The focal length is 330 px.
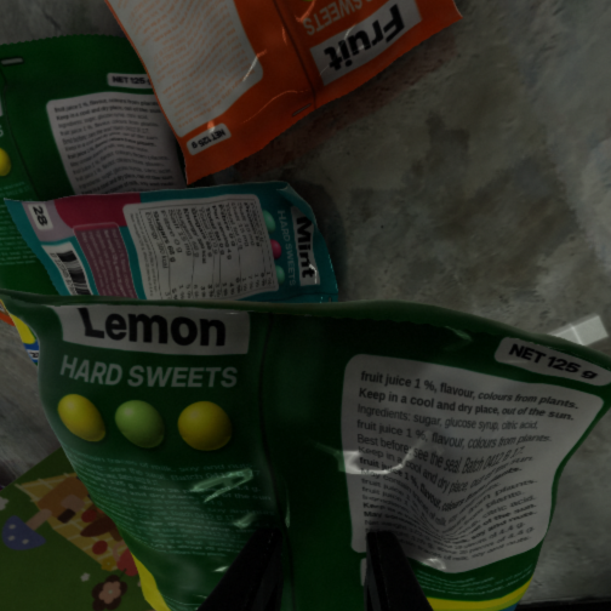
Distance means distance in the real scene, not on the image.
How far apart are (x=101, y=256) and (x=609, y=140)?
23.2 centimetres

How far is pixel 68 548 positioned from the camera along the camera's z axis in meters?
0.305

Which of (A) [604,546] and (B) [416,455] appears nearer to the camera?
(B) [416,455]

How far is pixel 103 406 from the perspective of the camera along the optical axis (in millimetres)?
68

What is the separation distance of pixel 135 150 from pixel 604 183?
0.228 metres

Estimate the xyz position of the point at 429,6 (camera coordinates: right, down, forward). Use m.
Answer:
(0.050, -0.108, 0.145)

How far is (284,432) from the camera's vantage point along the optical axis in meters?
0.061

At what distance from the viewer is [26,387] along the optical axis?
376mm

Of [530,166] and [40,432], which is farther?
[40,432]

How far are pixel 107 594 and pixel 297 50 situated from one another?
44.1 cm

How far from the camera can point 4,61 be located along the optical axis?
7.56 inches

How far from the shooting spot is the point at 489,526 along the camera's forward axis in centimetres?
6.7

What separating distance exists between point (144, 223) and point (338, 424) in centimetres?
14.7

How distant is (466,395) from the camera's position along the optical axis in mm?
59

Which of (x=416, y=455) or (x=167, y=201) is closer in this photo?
(x=416, y=455)

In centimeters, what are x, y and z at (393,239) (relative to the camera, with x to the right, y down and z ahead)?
(5.2, -3.1, 19.0)

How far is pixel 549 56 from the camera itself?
14.5 cm
